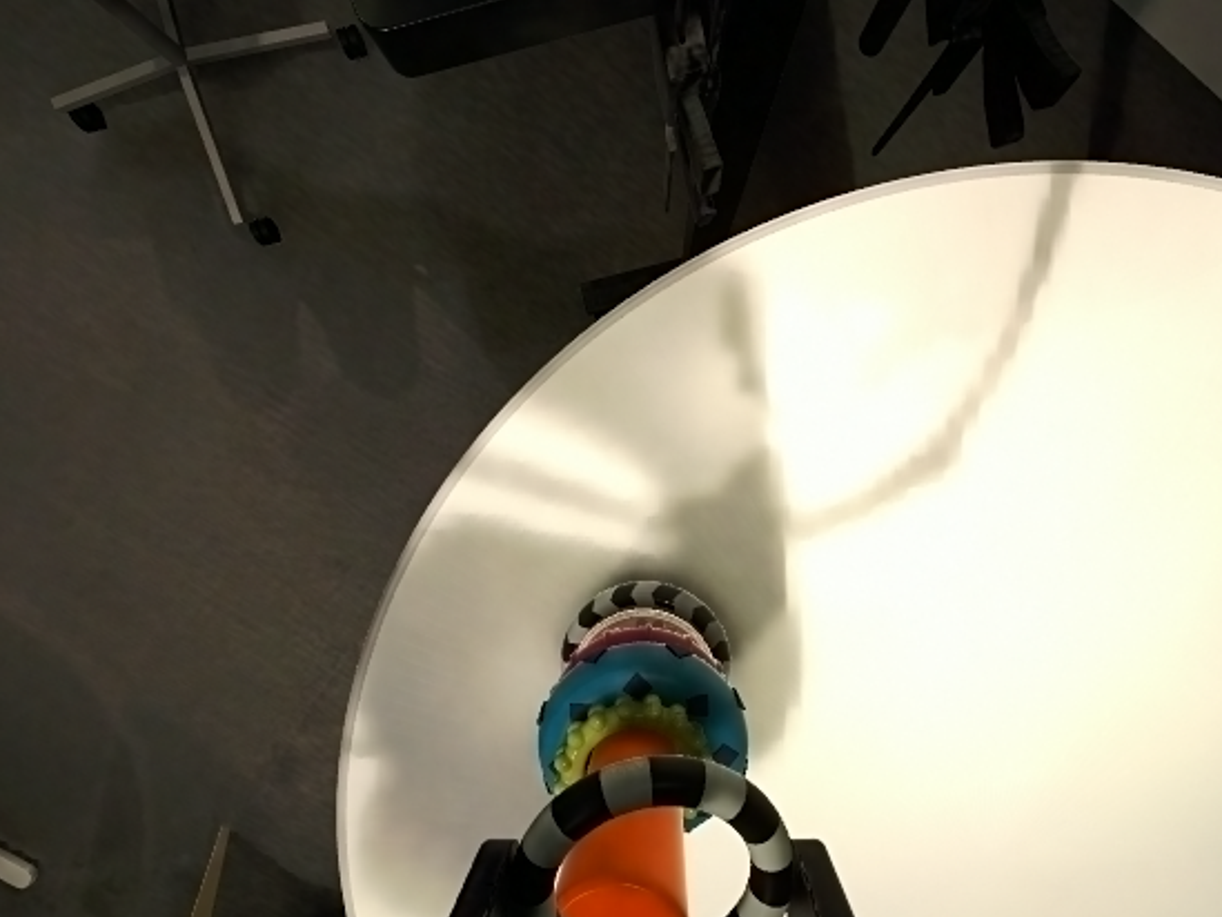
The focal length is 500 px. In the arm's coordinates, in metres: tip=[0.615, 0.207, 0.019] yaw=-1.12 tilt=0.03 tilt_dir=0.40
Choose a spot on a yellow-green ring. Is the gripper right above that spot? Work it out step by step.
Yellow-green ring: at (597, 728)
Spot straight below the gripper: (656, 667)
Error right in the picture: about -0.023 m
Error up in the picture: about -0.019 m
Picture right, in the arm's axes = (cos(yaw), sin(yaw)) = (cos(-1.12), sin(-1.12)) = (0.436, -0.900)
Picture up, in the arm's axes = (-sin(yaw), cos(yaw)) = (0.900, 0.436)
Move = error right * picture right + error up * picture up = -0.023 * (0.436, -0.900) + (-0.019) * (0.900, 0.436) = (-0.027, 0.012) m
New position = tip + move = (0.615, 0.207) + (-0.027, 0.012) = (0.588, 0.219) m
Distance to move = sqrt((-0.027)^2 + 0.012^2) = 0.030 m
Lined up (within 0.02 m)? 0.030 >= 0.02, so no
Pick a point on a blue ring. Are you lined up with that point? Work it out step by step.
Blue ring: at (731, 737)
Spot straight below the gripper: (656, 667)
Error right in the picture: about 0.033 m
Error up in the picture: about -0.033 m
Picture right, in the arm's axes = (cos(yaw), sin(yaw)) = (cos(-1.12), sin(-1.12)) = (0.436, -0.900)
Picture up, in the arm's axes = (-sin(yaw), cos(yaw)) = (0.900, 0.436)
Move = error right * picture right + error up * picture up = 0.033 * (0.436, -0.900) + (-0.033) * (0.900, 0.436) = (-0.015, -0.044) m
New position = tip + move = (0.615, 0.207) + (-0.015, -0.044) = (0.600, 0.163) m
Distance to move = sqrt((-0.015)^2 + (-0.044)^2) = 0.046 m
Lined up (within 0.02 m)? 0.046 >= 0.02, so no
